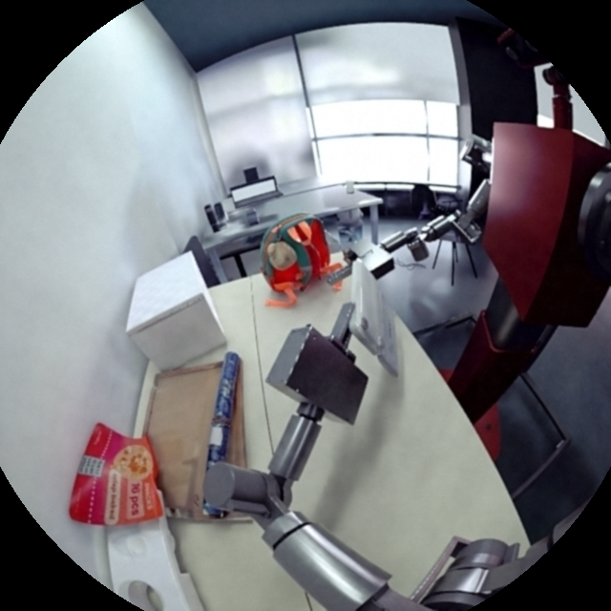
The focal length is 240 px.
Query: Which lies at a shorter distance from the camera: the large white lidded box near (192, 321) or the spot at (412, 405)?
Result: spot at (412, 405)
Query: How far is the spot at (172, 224) from where the picture was taken? Use centimetres. A rough figure will do. Number only.
Result: 116
Query: What depth does the camera see the blue patterned roll near (218, 447) at? Use centimetres. A rough figure will do. Number only.
Result: 38
Query: Report the depth value at the red food pouch near (128, 495). Use centimetres. A rough figure will do. Number only.
Result: 26
Query: camera to the spot at (83, 160) distance pls
Use centimetres. A rough figure will do. Number only.
Result: 42
Query: depth of the spot at (461, 505)
Use centimetres. A rough figure will do. Number only.
Result: 25
Query: Which one's nearer, the spot at (416, 322) or the spot at (395, 558)?
Result: spot at (395, 558)
